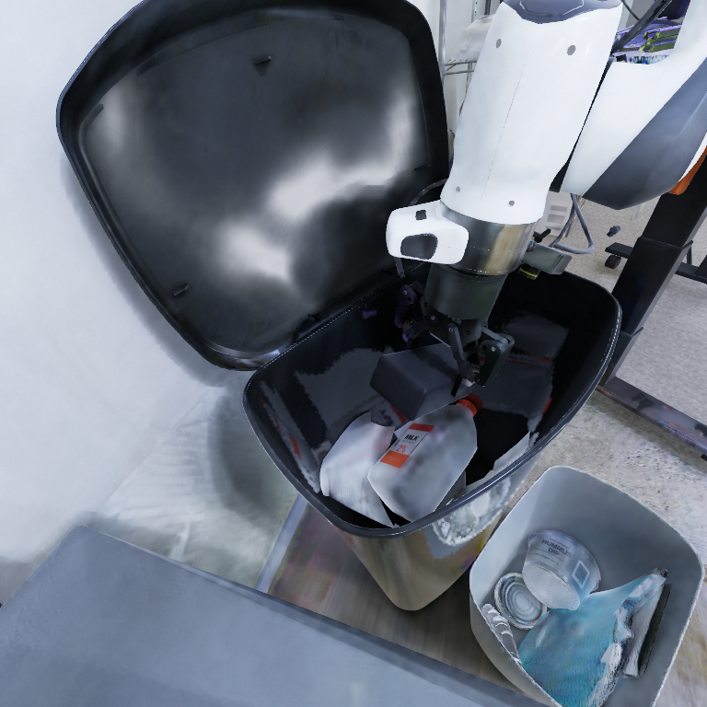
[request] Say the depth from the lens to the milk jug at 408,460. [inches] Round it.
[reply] Estimated at 22 inches.
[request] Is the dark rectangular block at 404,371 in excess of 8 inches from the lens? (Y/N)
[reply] Y
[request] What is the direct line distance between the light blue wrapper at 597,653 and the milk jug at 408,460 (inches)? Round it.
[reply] That's roughly 14 inches.
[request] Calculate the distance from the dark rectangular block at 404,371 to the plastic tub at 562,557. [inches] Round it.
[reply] Straight line: 19 inches.
